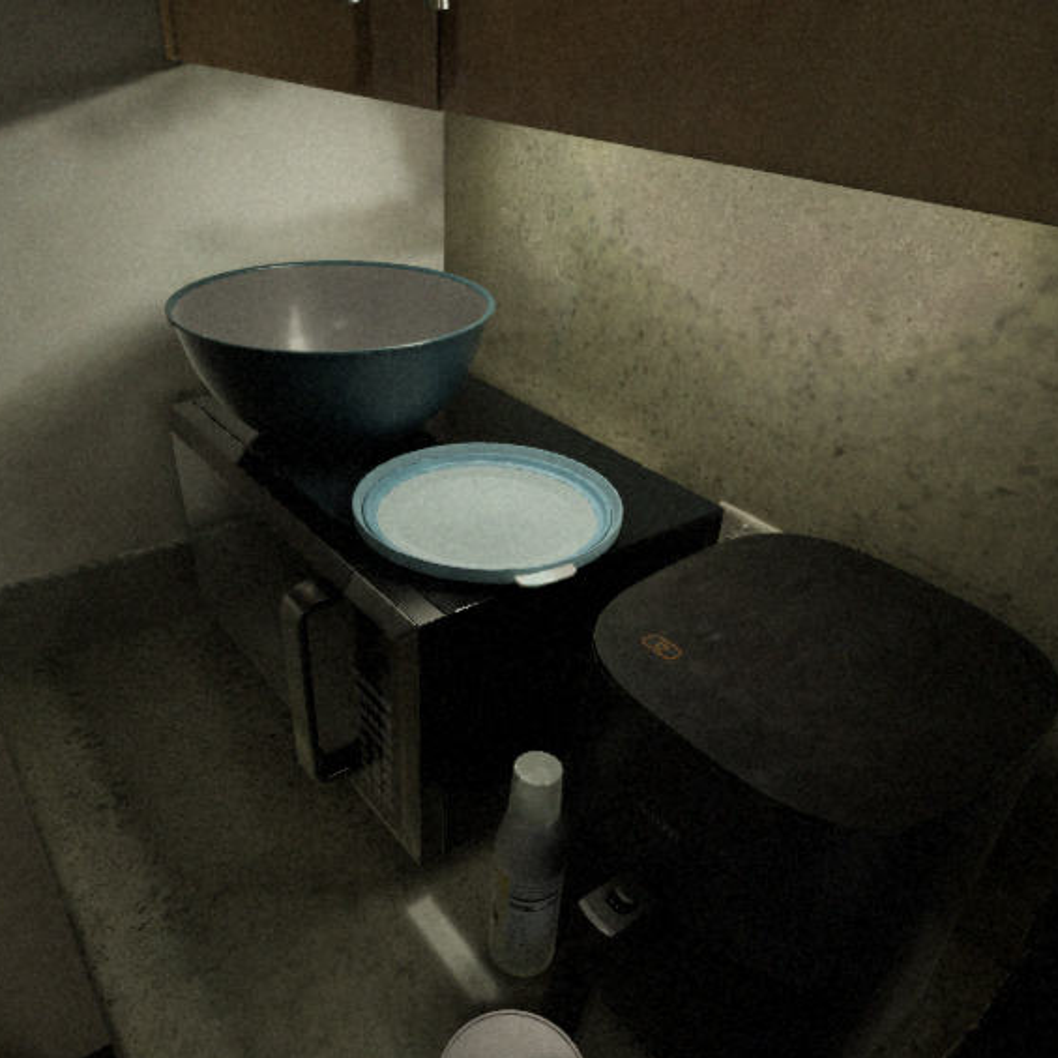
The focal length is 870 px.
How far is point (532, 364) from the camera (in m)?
0.973
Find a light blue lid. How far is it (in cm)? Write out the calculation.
Position in the image: (470, 538)
Edges: (352, 503), (621, 523)
Size in pixels = sqrt((621 - 352)^2 + (523 - 503)^2) = 270 px
Real size: about 22.1 cm
Distance from the camera = focal length * real size / size in pixels = 870 * 22.1 / 270 = 71.2 cm
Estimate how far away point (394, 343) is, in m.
0.935
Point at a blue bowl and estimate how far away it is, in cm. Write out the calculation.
Position in the image: (352, 362)
Edges: (187, 356), (477, 356)
Size in pixels = 477 - 187 = 290 px
Real size: about 24.9 cm
Distance from the camera = focal length * real size / size in pixels = 870 * 24.9 / 290 = 74.7 cm
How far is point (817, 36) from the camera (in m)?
0.303
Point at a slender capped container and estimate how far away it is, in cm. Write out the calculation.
Position in the image: (523, 866)
Edges: (492, 888), (561, 896)
Size in pixels = sqrt((561 - 492)^2 + (896 - 888)^2) = 69 px
Real size: about 5.1 cm
Distance from the camera = focal length * real size / size in pixels = 870 * 5.1 / 69 = 64.3 cm
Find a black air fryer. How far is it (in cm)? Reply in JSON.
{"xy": [856, 817], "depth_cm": 45.4}
